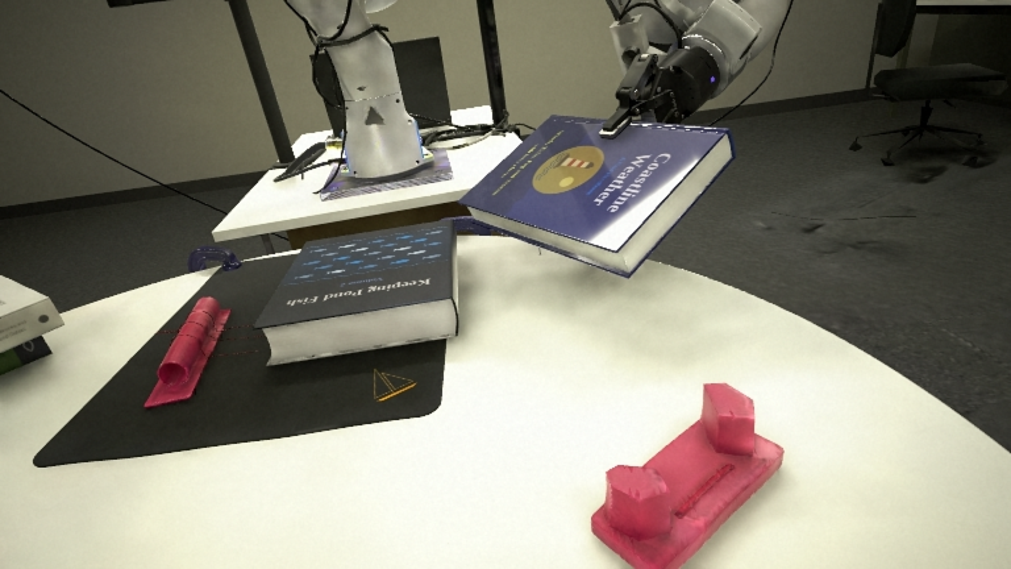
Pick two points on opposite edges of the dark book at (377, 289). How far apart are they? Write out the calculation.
Physical size ≈ 21.1 cm
Opposite edges: (264, 307), (456, 277)
Apparent size = sqrt((456 - 264)^2 + (307 - 277)^2) = 194 px
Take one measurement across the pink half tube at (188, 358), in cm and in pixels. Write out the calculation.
Physical size ≈ 4.0 cm
Opposite edges: (169, 347), (203, 367)
Apparent size = sqrt((203 - 169)^2 + (367 - 347)^2) = 39 px
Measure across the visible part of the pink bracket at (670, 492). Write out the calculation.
Physical size ≈ 13.0 cm
Opposite edges: (612, 550), (754, 409)
Apparent size = sqrt((754 - 612)^2 + (550 - 409)^2) = 200 px
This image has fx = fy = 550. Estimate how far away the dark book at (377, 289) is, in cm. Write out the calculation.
Depth = focal length * physical size / apparent size = 550 * 21.1 / 194 = 59.8 cm
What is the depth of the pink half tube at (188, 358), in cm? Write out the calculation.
Depth = focal length * physical size / apparent size = 550 * 4.0 / 39 = 56.4 cm
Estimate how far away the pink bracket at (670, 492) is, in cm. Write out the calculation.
Depth = focal length * physical size / apparent size = 550 * 13.0 / 200 = 35.8 cm
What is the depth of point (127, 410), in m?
0.539
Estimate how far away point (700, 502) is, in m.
0.343
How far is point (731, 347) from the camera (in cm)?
50.6
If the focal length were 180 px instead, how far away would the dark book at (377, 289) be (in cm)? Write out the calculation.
Depth = focal length * physical size / apparent size = 180 * 21.1 / 194 = 19.6 cm
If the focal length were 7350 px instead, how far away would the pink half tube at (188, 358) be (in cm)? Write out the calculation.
Depth = focal length * physical size / apparent size = 7350 * 4.0 / 39 = 753.8 cm
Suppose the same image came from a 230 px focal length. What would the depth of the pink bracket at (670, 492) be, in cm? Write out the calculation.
Depth = focal length * physical size / apparent size = 230 * 13.0 / 200 = 14.9 cm
